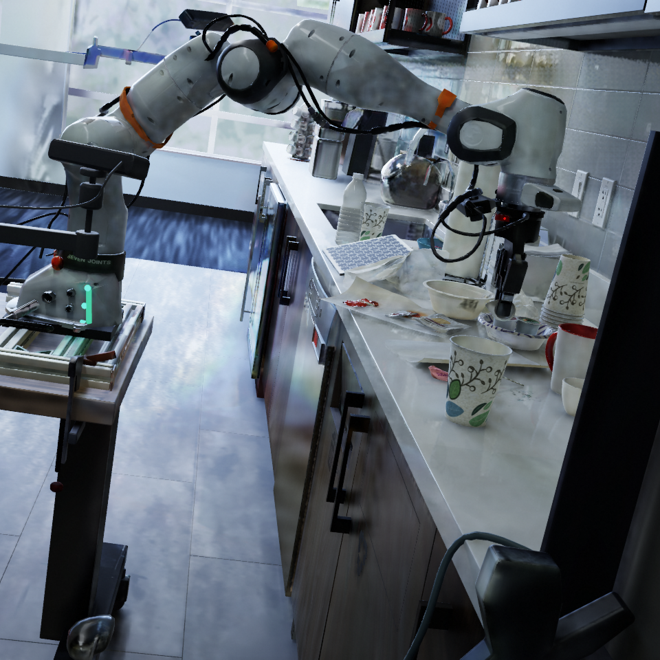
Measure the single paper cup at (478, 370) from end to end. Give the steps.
Real size ≈ 13.4 cm
Edge pixels: (475, 427), (481, 337)
Size in pixels = √((481 − 475)² + (427 − 337)²) = 90 px
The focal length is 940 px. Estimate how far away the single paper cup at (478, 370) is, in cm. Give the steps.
Distance from the camera = focal length × real size / size in pixels = 940 × 13.4 / 90 = 140.0 cm
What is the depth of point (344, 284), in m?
2.131
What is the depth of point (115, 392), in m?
1.617
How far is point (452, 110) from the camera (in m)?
1.599
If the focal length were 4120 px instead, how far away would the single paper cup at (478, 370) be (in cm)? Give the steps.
Distance from the camera = focal length × real size / size in pixels = 4120 × 13.4 / 90 = 613.4 cm
